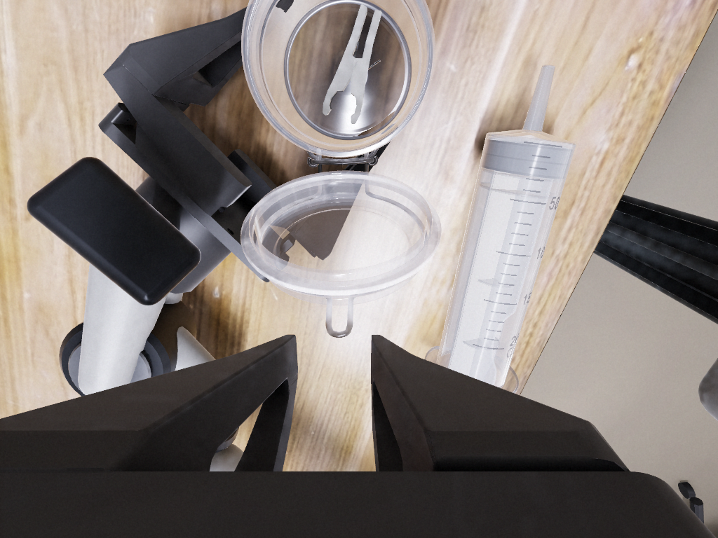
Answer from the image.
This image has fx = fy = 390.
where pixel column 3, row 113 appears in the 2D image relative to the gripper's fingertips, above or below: above
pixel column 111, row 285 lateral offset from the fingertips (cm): left 11
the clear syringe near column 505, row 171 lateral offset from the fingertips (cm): right 9
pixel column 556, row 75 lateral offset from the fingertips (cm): right 13
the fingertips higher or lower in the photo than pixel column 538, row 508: higher
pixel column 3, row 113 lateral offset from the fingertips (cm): left 21
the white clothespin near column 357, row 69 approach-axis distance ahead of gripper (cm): 14
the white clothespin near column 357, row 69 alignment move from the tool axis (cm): right 1, up 10
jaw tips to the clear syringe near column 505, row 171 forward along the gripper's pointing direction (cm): 12
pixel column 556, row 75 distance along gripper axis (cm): 16
